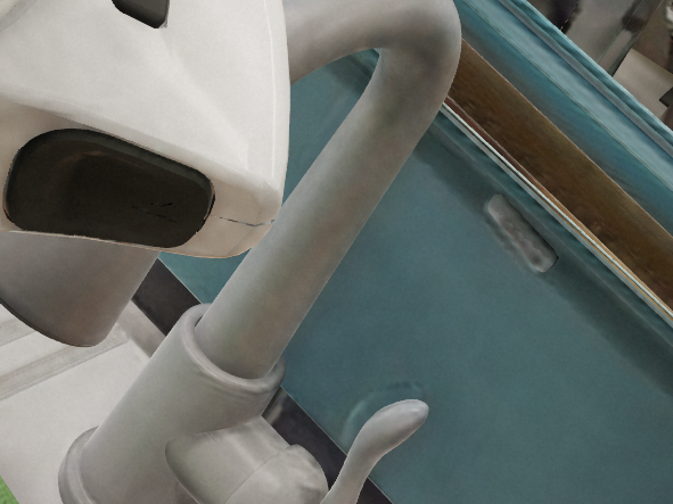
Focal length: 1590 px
The spot at 508,439 further away than the grey faucet at 423,87? Answer: Yes
How distant is the grey faucet at 423,87 from the faucet lever at 341,500? Round it. Answer in a sentence. Answer: The grey faucet at 423,87 lies at a distance from the faucet lever at 341,500 of about 0.13 metres.
Who is nearer to the camera, the spot at 175,156 or the spot at 501,348? Answer in a sentence. Answer: The nearer to the camera, of the spot at 175,156 and the spot at 501,348, is the spot at 175,156.
what is distance of the faucet lever at 341,500 to the camera
Round it. Answer in a sentence. Answer: Along the camera's viewing axis, the faucet lever at 341,500 is 0.45 metres out.
